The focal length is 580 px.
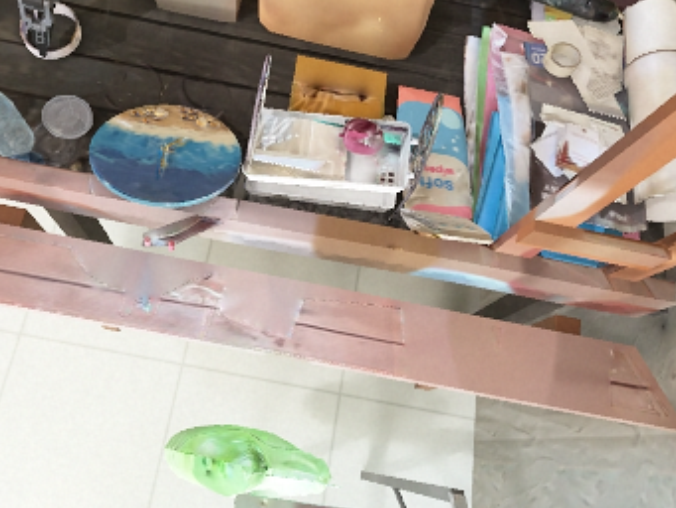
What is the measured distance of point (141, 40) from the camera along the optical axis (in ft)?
2.934

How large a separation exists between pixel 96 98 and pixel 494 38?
24.31 inches

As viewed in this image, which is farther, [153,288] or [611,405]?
[611,405]

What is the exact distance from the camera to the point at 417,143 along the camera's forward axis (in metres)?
0.776

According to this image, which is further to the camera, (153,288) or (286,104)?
(286,104)

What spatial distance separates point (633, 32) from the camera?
3.157 feet

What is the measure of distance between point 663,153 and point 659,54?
0.466 metres

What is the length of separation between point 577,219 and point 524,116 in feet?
0.814

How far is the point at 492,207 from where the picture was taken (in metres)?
0.844

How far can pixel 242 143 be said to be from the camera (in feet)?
2.842

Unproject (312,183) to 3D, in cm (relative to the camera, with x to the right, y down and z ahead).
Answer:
(-3.4, -9.0, 75.4)

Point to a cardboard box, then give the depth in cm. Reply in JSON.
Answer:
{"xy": [312, 10], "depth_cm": 87.0}

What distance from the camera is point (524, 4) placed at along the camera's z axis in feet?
3.393

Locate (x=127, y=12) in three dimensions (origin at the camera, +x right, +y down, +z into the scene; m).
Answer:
(-0.329, -0.375, 0.906)

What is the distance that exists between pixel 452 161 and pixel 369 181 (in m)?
0.172

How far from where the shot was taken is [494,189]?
2.799 feet

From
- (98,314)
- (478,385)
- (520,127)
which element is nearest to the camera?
(98,314)

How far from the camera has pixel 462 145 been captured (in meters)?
0.903

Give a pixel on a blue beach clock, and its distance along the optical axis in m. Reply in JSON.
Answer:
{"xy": [165, 173], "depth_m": 0.756}
